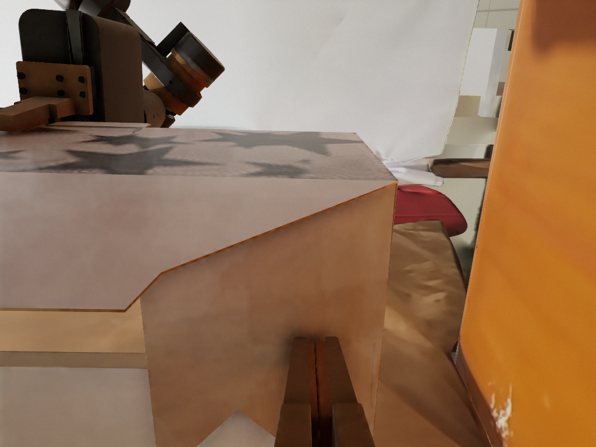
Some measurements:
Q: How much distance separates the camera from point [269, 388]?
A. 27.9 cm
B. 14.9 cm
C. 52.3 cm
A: B
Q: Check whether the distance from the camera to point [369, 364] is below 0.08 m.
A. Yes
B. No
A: B
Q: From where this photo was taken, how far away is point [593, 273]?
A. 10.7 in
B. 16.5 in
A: B
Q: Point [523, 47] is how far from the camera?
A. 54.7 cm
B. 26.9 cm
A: A
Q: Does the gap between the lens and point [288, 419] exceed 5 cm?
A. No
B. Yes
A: B
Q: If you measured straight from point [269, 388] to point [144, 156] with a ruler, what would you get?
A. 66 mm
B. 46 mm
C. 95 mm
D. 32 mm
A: C
